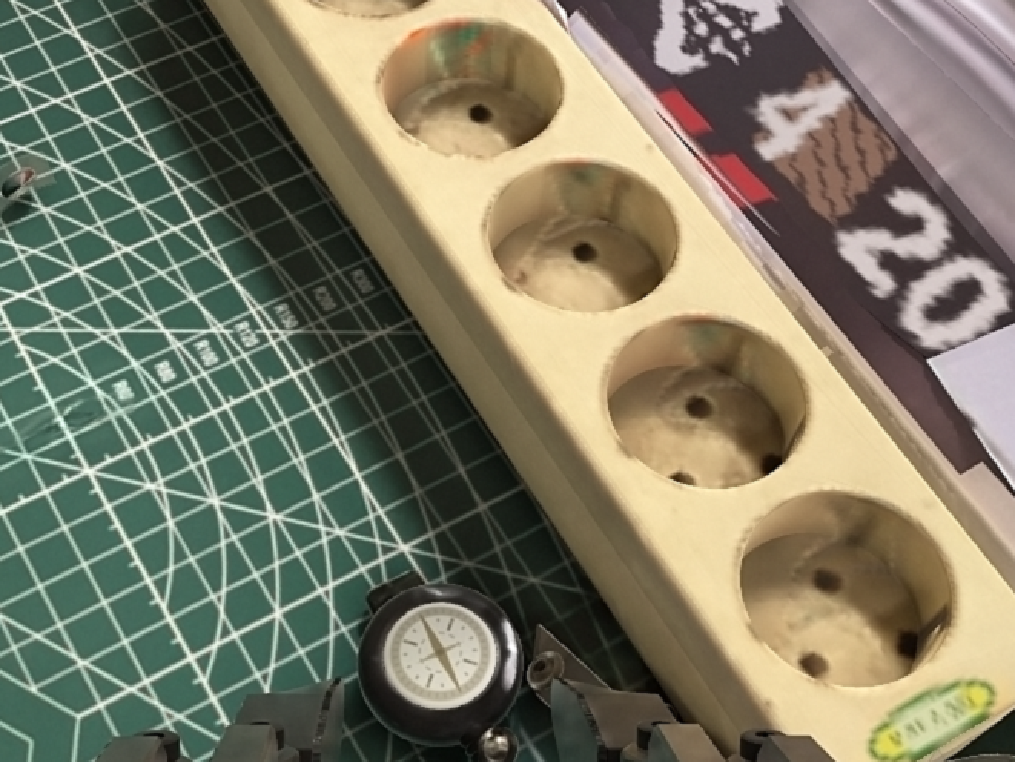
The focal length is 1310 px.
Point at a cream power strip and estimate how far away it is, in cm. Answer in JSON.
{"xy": [423, 132], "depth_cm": 29.7}
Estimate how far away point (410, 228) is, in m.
0.277
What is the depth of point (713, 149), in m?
0.289
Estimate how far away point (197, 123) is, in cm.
32.7
